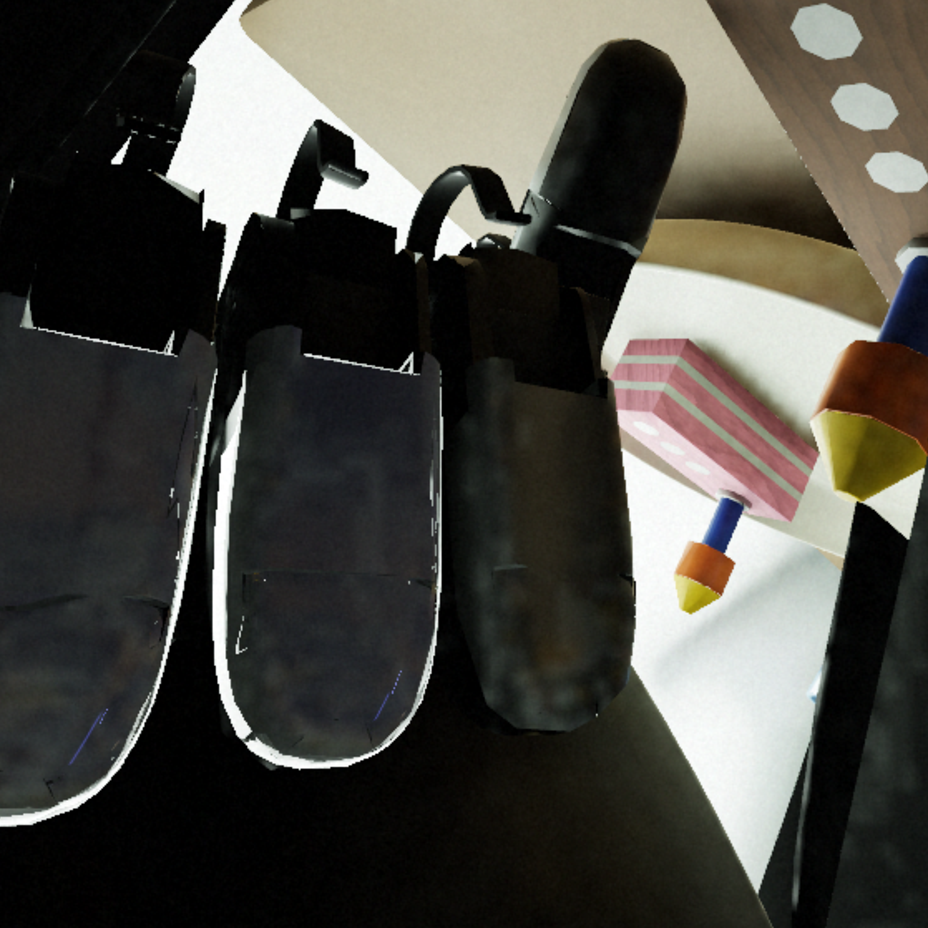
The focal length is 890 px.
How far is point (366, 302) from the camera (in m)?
0.083
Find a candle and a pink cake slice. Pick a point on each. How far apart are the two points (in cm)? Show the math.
Candle: pixel (693, 573), depth ≈ 30.2 cm
Pink cake slice: pixel (678, 395), depth ≈ 28.3 cm
Gap in the image plane ≈ 6.2 cm
Depth gap = 30.2 − 28.3 = 1.9 cm
Total distance = √(gap in the image plane² + depth gap²) = √(6.2² + 1.9²) = 6.5 cm
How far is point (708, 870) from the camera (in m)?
0.097
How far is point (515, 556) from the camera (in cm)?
7.3
